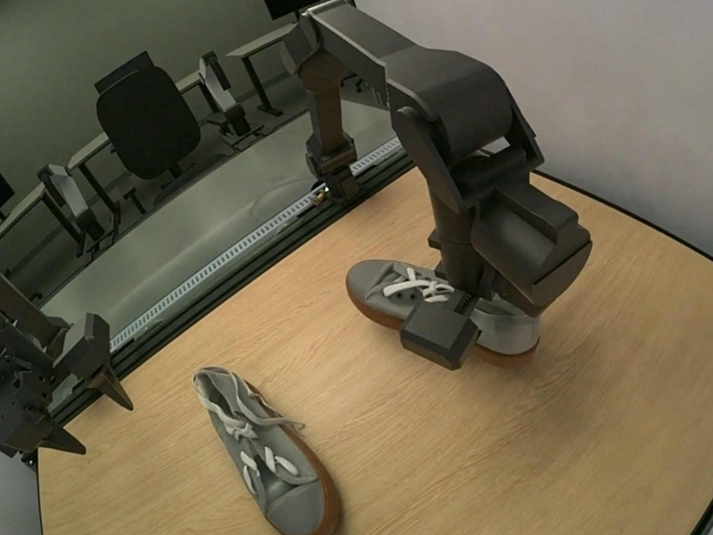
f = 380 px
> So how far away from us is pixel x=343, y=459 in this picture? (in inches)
Its depth is about 15.6 inches.
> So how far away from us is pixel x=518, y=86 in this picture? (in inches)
Its depth is about 23.1 inches.
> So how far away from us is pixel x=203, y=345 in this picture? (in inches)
Its depth is about 23.1 inches.
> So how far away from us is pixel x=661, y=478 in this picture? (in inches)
Its depth is about 10.0 inches.
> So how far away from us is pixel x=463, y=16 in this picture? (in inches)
Its depth is about 22.5 inches.
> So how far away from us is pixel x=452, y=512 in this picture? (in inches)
Its depth is about 12.6 inches.
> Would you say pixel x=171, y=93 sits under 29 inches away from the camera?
No
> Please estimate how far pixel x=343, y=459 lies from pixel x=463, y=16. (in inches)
About 29.0 inches.
